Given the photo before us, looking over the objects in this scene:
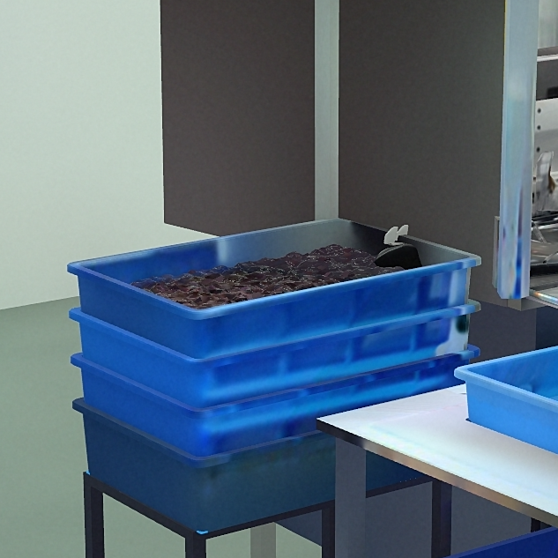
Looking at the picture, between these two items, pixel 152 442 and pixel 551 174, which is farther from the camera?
pixel 551 174

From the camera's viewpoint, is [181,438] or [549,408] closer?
[549,408]

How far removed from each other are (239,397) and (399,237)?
0.555 m

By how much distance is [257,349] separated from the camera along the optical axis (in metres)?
3.418

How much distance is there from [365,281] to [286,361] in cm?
19.2

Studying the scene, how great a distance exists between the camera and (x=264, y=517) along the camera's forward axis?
11.537 ft

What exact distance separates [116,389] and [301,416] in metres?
0.325

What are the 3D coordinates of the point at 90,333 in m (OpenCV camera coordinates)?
(-0.325, 0.094, 3.631)

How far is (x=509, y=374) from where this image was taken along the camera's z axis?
11.381 ft

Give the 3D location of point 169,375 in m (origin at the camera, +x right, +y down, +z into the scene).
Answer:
(-0.178, 0.158, 3.440)

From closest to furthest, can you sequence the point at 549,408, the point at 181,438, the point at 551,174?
the point at 549,408 → the point at 181,438 → the point at 551,174

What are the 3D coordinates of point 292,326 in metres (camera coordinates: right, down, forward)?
(0.022, 0.078, 3.462)

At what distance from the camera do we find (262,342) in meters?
3.433

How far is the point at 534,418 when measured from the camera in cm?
328.8

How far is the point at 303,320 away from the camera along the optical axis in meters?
3.474

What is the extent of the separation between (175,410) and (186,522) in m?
0.201

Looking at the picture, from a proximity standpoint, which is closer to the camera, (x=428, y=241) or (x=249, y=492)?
(x=249, y=492)

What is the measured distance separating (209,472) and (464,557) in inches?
17.20

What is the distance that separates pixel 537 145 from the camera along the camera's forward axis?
13.407ft

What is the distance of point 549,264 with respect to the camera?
3748mm

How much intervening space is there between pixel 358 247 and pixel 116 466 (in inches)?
25.33

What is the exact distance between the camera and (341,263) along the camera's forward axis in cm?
384.8

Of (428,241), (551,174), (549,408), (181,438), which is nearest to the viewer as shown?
(549,408)
